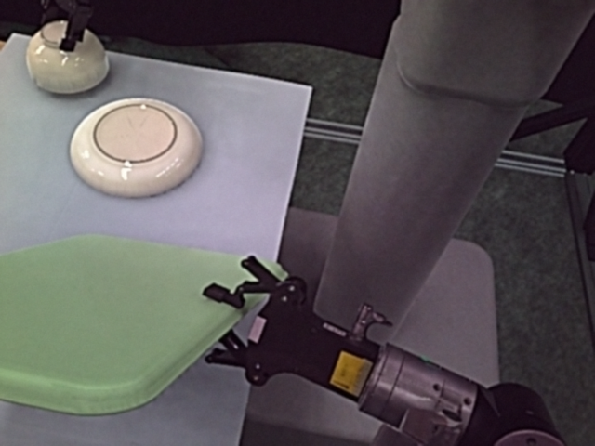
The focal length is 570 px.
the white plate at pixel <132, 140> depth (from camera): 30.4 inches
camera range to the small white bowl at pixel <60, 72>: 31.6 inches
estimated depth of the spot at <69, 87>: 32.3 inches
the spot at <134, 248> distance to camera: 24.3 inches
camera-to-spot at <118, 435> distance: 22.8 inches
measured depth of the spot at <288, 291>: 17.3 inches
